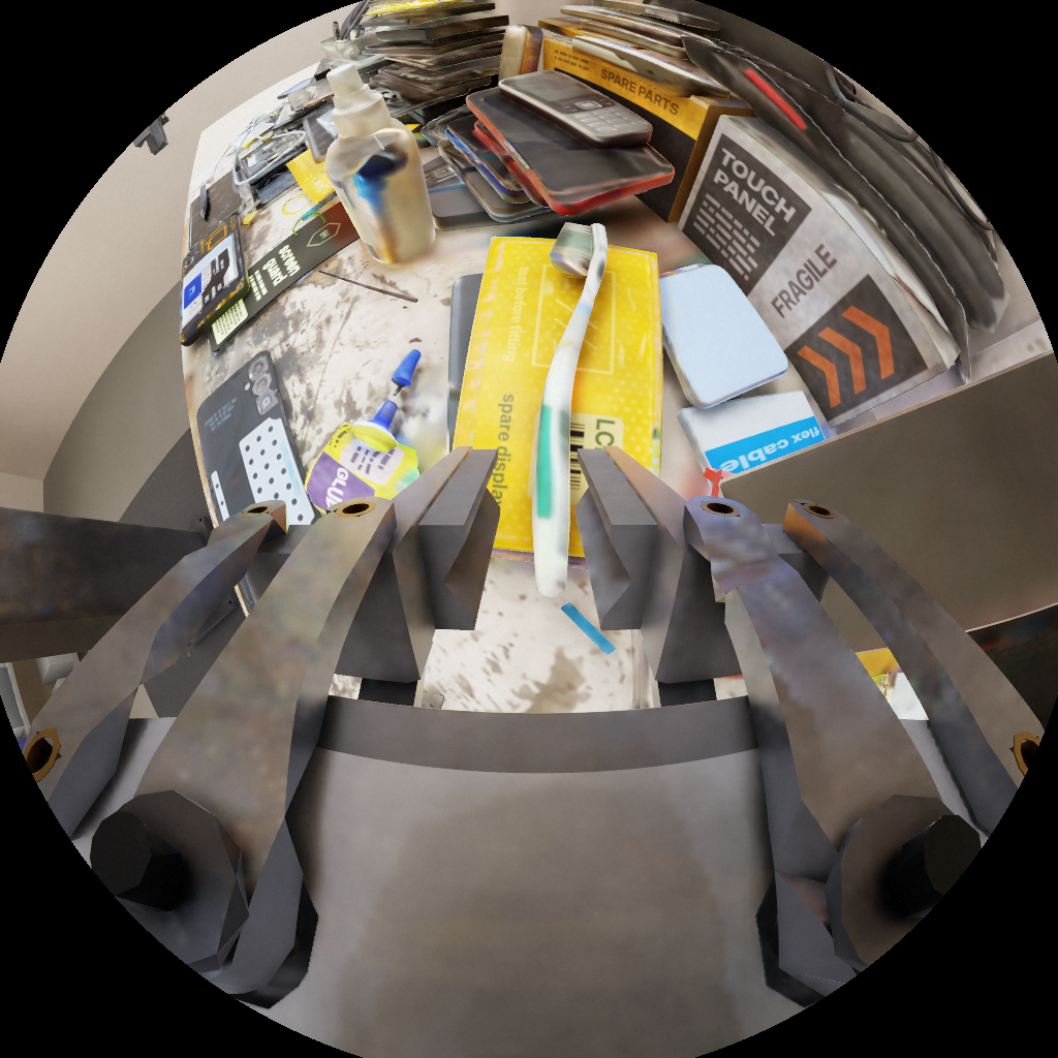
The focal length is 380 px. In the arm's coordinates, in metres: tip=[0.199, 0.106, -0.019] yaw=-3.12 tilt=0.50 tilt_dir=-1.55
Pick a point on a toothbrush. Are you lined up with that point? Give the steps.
Toothbrush: at (581, 257)
Spot straight below the gripper: (537, 497)
Gap right in the picture ≈ 0.020 m
Gap up in the picture ≈ 0.110 m
Picture right, in the arm's axes = (cos(yaw), sin(yaw)) = (cos(-3.12), sin(-3.12)) = (-1.000, -0.022)
Picture up, in the arm's axes = (-sin(yaw), cos(yaw)) = (0.022, -1.000)
Move = gap right × picture right + gap up × picture up = 0.020 × (-1.000, -0.022) + 0.110 × (0.022, -1.000) = (-0.018, -0.110) m
Target = tip + move = (0.199, 0.106) + (-0.018, -0.110) = (0.181, -0.004) m
Distance to move = √((-0.018)² + (-0.110)²) = 0.111 m
Lined up (within 0.02 m)? 0.111 ≥ 0.02, so no
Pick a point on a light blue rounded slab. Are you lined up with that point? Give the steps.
Light blue rounded slab: at (719, 352)
Spot straight below the gripper: (537, 497)
Gap right in the picture ≈ 0.092 m
Gap up in the picture ≈ 0.079 m
Picture right, in the arm's axes = (cos(yaw), sin(yaw)) = (cos(-3.12), sin(-3.12)) = (-1.000, -0.022)
Picture up, in the arm's axes = (-sin(yaw), cos(yaw)) = (0.022, -1.000)
Move = gap right × picture right + gap up × picture up = 0.092 × (-1.000, -0.022) + 0.079 × (0.022, -1.000) = (-0.090, -0.081) m
Target = tip + move = (0.199, 0.106) + (-0.090, -0.081) = (0.109, 0.025) m
Distance to move = √((-0.090)² + (-0.081)²) = 0.121 m
Lined up (within 0.02 m)? 0.121 ≥ 0.02, so no
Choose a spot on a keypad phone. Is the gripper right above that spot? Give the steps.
Keypad phone: at (588, 122)
Spot straight below the gripper: (537, 497)
Gap right in the picture ≈ 0.030 m
Gap up in the picture ≈ 0.211 m
Picture right, in the arm's axes = (cos(yaw), sin(yaw)) = (cos(-3.12), sin(-3.12)) = (-1.000, -0.022)
Picture up, in the arm's axes = (-sin(yaw), cos(yaw)) = (0.022, -1.000)
Move = gap right × picture right + gap up × picture up = 0.030 × (-1.000, -0.022) + 0.211 × (0.022, -1.000) = (-0.025, -0.212) m
Target = tip + move = (0.199, 0.106) + (-0.025, -0.212) = (0.174, -0.106) m
Distance to move = √((-0.025)² + (-0.212)²) = 0.213 m
Lined up (within 0.02 m)? 0.213 ≥ 0.02, so no
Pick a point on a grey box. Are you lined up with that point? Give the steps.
Grey box: at (809, 262)
Spot straight below the gripper: (537, 497)
Gap right in the picture ≈ 0.140 m
Gap up in the picture ≈ 0.123 m
Picture right, in the arm's axes = (cos(yaw), sin(yaw)) = (cos(-3.12), sin(-3.12)) = (-1.000, -0.022)
Picture up, in the arm's axes = (-sin(yaw), cos(yaw)) = (0.022, -1.000)
Move = gap right × picture right + gap up × picture up = 0.140 × (-1.000, -0.022) + 0.123 × (0.022, -1.000) = (-0.137, -0.126) m
Target = tip + move = (0.199, 0.106) + (-0.137, -0.126) = (0.062, -0.020) m
Distance to move = √((-0.137)² + (-0.126)²) = 0.186 m
Lined up (within 0.02 m)? 0.186 ≥ 0.02, so no
